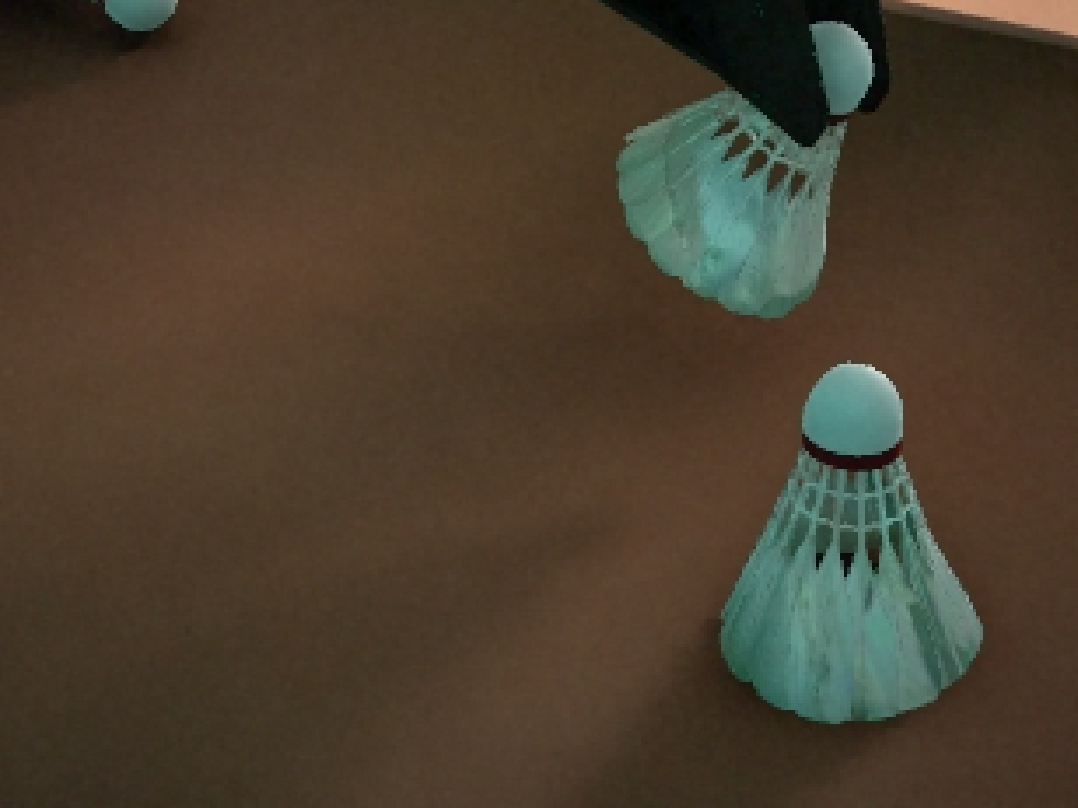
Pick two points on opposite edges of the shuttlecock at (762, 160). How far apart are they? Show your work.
True size ≈ 5.3 cm
Endpoints: (641, 129), (832, 179)
Apparent size = √((832 − 641)² + (179 − 129)²) = 197 px
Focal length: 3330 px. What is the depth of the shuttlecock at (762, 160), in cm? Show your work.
Depth = focal length × true size ÷ apparent size = 3330 × 5.3 ÷ 197 = 89.6 cm
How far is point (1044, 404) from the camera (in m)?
0.867
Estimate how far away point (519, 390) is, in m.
0.879
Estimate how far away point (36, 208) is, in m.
0.973
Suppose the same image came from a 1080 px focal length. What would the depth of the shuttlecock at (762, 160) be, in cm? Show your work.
Depth = focal length × true size ÷ apparent size = 1080 × 5.3 ÷ 197 = 29.1 cm
